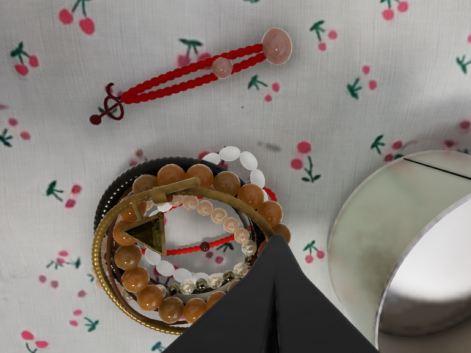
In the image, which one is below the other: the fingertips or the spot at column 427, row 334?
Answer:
the spot at column 427, row 334
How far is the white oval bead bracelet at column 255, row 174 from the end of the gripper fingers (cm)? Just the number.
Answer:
3.4
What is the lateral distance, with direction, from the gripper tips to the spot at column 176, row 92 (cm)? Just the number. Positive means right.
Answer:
-4.2
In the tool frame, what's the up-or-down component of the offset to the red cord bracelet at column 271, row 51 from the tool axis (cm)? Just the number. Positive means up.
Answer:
+6.6
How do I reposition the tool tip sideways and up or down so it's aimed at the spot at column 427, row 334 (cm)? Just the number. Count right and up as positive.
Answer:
+8.0, -6.9
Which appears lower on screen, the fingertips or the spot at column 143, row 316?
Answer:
the spot at column 143, row 316
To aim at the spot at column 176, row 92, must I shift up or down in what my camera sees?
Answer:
up
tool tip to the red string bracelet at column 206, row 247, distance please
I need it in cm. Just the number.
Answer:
4.6
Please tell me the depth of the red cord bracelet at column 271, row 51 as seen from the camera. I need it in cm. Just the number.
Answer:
11.8
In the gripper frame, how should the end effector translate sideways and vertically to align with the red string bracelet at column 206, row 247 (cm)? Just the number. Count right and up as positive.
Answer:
-3.4, -2.1
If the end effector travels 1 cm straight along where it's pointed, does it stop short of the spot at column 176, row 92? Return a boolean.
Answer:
true
